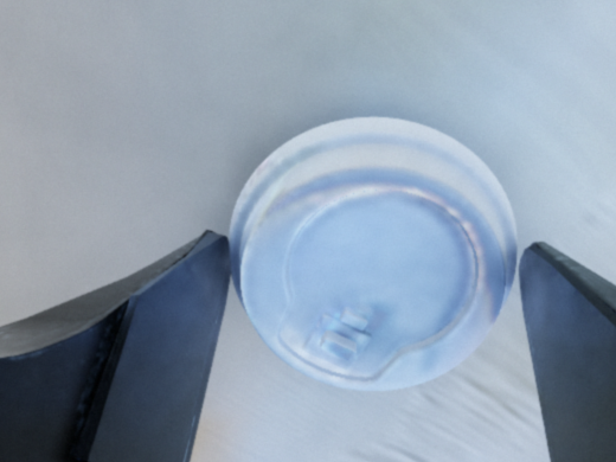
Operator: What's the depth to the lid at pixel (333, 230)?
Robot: About 5.2 inches.
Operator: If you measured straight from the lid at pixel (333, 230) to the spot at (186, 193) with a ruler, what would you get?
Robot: I get 2.7 inches.
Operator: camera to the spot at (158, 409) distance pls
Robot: Looks like 4.3 inches.
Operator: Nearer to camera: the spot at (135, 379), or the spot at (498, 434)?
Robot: The spot at (135, 379) is closer.
